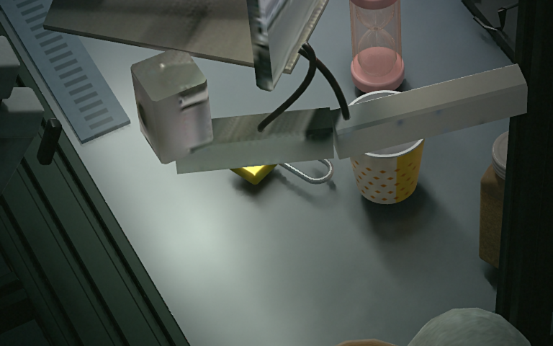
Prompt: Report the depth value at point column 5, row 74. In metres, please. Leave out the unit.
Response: 1.28

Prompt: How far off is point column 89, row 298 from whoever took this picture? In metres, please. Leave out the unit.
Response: 1.41

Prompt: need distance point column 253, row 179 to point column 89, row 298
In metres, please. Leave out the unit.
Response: 0.16

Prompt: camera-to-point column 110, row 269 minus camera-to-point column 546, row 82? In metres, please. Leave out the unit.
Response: 0.33

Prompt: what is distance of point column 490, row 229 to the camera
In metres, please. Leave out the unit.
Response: 1.35

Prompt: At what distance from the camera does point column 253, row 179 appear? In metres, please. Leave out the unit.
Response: 1.44

